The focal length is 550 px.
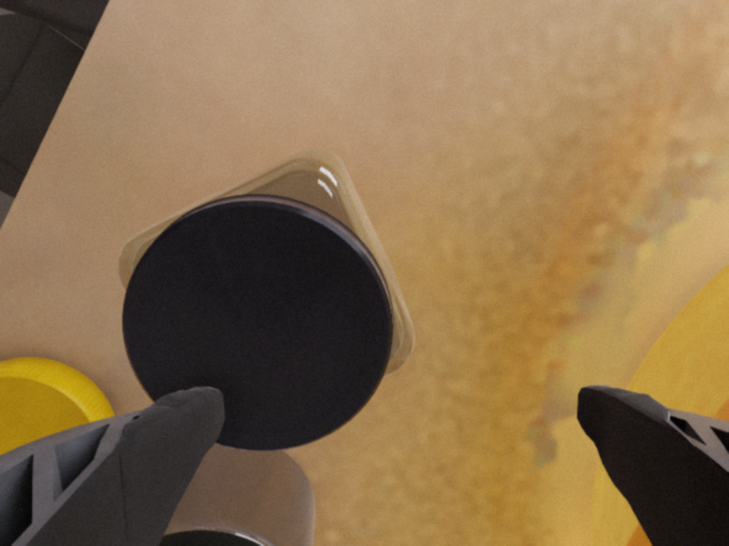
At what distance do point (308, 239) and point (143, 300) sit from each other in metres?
0.046

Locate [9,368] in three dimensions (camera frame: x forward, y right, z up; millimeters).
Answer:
(242, -158, -42)

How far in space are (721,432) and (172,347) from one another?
123 mm

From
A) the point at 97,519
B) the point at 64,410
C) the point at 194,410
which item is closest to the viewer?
the point at 97,519

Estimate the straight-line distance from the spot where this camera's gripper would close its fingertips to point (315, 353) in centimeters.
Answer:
3.8

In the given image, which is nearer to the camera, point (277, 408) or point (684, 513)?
point (684, 513)

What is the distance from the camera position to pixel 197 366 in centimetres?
14.7

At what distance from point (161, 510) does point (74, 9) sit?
47.5 cm

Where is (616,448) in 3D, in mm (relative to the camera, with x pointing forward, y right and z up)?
(104, 48, -33)

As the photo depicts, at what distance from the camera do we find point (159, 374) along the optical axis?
147 millimetres

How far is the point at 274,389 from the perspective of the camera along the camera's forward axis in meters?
0.149

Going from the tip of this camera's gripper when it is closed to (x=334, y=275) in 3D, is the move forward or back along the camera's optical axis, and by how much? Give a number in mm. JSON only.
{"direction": "forward", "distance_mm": 25}

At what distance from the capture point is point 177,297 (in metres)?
0.142

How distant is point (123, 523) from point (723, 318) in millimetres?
211

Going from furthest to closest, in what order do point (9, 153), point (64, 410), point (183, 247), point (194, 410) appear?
1. point (9, 153)
2. point (64, 410)
3. point (183, 247)
4. point (194, 410)

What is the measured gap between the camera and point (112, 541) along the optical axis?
0.262 feet

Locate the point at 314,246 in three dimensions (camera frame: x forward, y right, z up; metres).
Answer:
(0.140, -0.013, 0.007)

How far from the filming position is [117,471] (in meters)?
0.082

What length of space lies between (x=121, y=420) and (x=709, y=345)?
0.199m

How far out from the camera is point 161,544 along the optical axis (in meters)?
0.193

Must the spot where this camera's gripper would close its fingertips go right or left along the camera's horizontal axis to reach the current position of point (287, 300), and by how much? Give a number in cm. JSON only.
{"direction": "left", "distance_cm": 2.6}

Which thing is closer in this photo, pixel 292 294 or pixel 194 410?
pixel 194 410

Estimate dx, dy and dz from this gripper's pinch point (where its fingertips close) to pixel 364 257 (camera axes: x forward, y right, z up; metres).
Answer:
(0.024, -0.005, 0.039)

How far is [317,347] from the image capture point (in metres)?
0.147

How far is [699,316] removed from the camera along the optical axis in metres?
0.229

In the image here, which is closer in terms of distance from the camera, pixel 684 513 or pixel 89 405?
pixel 684 513

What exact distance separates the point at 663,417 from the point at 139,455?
86mm
